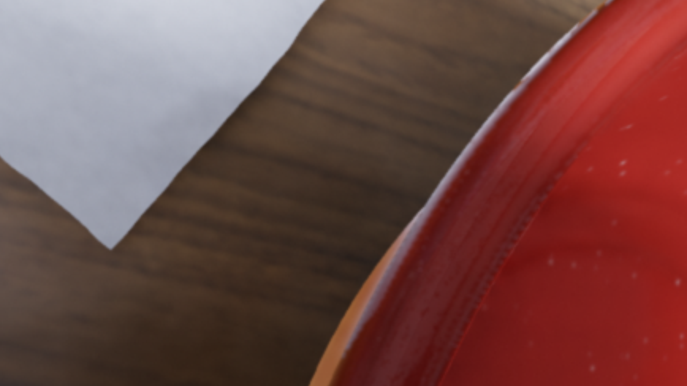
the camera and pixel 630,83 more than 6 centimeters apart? yes
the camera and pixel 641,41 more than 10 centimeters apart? no
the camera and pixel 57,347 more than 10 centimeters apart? yes
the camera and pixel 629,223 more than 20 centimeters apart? no
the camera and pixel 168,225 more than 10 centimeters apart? yes
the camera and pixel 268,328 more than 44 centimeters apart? no
